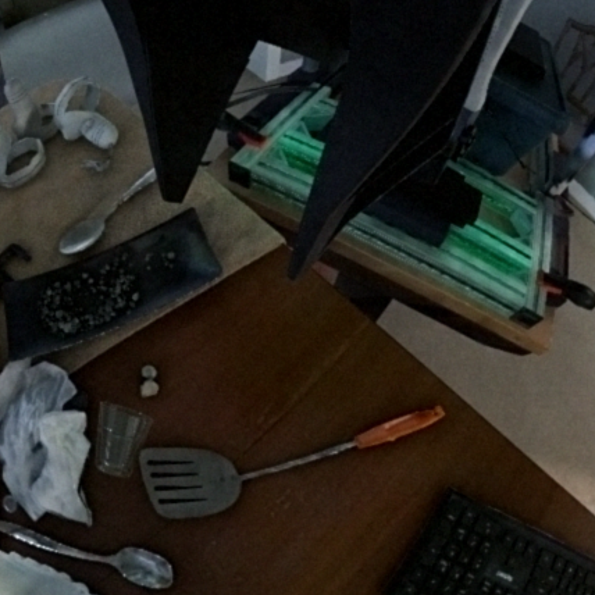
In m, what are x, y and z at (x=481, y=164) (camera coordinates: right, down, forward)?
(0.336, -0.241, 0.590)

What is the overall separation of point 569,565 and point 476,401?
92.9cm

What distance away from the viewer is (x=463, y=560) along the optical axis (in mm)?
281

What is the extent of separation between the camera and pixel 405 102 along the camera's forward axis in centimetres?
6.0

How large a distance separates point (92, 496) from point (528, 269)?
24.66 inches

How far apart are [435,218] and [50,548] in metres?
0.59

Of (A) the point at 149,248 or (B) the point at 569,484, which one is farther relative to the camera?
(B) the point at 569,484

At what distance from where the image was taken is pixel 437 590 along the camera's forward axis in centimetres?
26.6

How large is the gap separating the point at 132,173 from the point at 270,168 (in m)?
0.20

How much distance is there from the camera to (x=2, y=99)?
1.04 metres

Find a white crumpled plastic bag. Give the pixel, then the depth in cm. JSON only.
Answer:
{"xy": [50, 441], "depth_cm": 28.1}

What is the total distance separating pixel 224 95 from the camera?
13.5 centimetres

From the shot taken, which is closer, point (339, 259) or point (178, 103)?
point (178, 103)

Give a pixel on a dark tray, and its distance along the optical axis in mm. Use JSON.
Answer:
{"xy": [173, 238], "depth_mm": 409}

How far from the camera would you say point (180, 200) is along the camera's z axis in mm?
151

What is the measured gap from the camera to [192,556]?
0.29 meters

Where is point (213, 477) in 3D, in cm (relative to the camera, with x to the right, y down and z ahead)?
(-8.0, 16.8, 31.4)

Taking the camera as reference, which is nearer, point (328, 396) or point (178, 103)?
point (178, 103)

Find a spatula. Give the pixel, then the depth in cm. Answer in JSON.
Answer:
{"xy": [216, 478], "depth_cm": 31.4}

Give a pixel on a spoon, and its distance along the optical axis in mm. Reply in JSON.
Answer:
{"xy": [82, 237], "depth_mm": 413}

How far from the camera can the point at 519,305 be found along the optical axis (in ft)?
1.46
